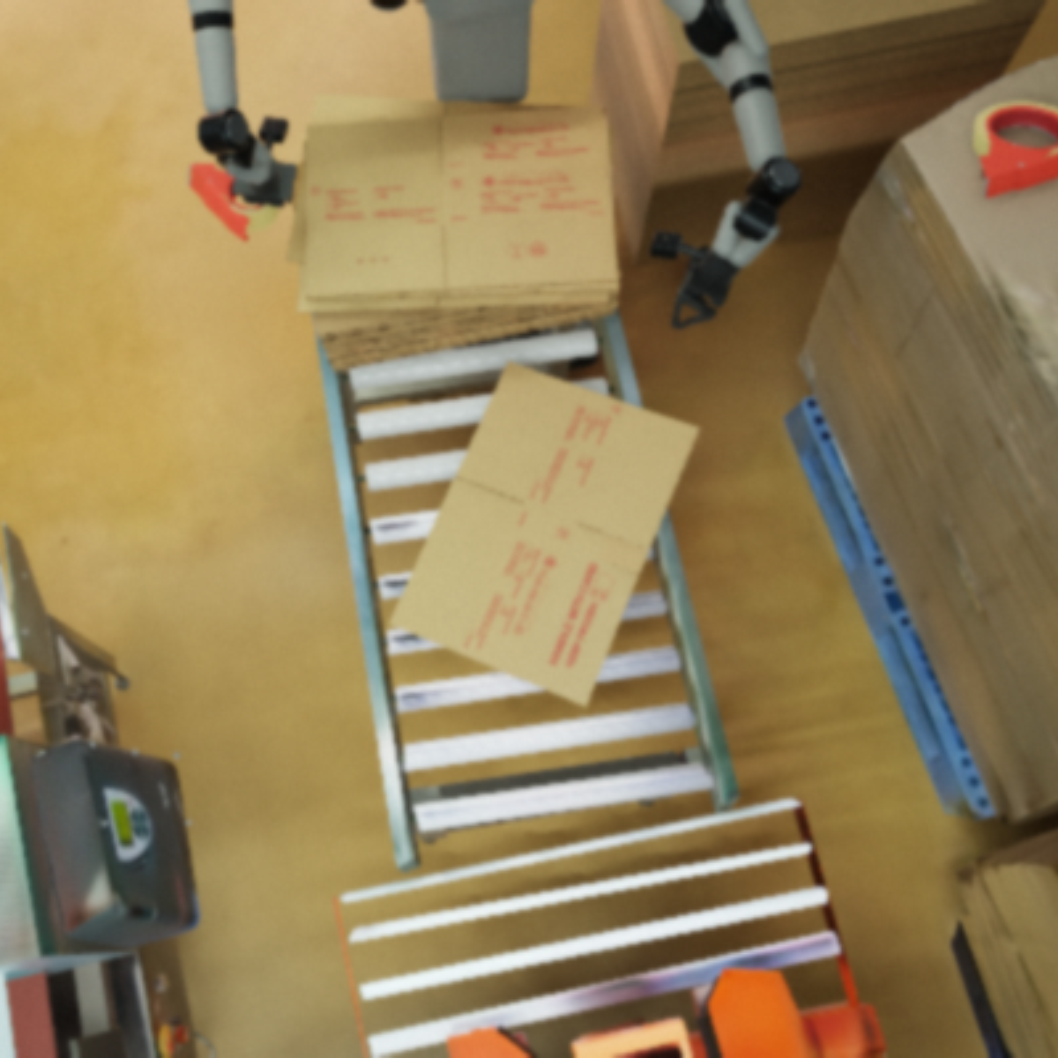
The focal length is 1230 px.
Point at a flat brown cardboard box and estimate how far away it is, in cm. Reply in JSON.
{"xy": [416, 239], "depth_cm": 213.0}
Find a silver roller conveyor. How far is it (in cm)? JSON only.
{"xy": [466, 800], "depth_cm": 201.3}
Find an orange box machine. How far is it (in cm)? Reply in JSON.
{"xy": [760, 1006], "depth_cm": 178.1}
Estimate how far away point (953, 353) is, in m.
2.079
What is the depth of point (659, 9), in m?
2.477
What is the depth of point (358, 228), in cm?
214.8
